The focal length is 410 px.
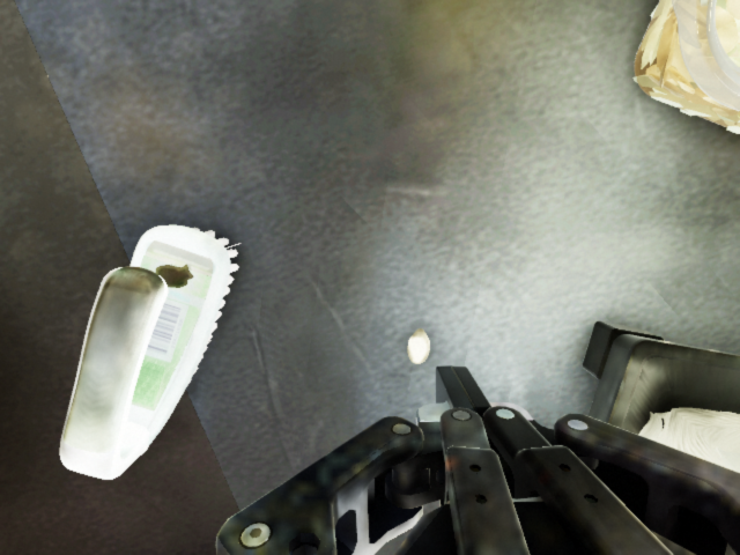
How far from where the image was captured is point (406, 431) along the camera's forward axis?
11.3 cm

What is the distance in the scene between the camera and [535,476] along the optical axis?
8.9 cm

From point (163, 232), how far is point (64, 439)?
3.31 inches

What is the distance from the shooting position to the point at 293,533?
0.255 feet

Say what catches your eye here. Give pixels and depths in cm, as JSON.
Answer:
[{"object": "white scrubbing brush", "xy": [163, 309], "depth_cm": 17.7}, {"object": "seed", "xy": [420, 352], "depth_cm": 20.8}]

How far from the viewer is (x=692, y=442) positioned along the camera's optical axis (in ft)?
0.511

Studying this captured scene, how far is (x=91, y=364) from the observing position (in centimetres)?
14.1

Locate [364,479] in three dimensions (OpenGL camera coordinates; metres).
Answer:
(-0.001, -0.048, -0.097)

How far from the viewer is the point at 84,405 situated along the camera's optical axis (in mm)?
144

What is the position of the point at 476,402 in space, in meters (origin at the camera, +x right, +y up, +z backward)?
(0.034, -0.040, -0.132)

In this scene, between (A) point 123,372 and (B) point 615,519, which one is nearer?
(B) point 615,519

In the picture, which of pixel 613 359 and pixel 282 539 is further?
pixel 613 359

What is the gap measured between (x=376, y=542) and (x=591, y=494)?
5.4 cm

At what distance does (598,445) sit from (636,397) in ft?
0.307

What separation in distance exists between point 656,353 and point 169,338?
0.686 ft

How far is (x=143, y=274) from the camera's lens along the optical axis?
5.68 inches

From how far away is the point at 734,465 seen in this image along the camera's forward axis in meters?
0.149

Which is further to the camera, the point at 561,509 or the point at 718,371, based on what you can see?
the point at 718,371
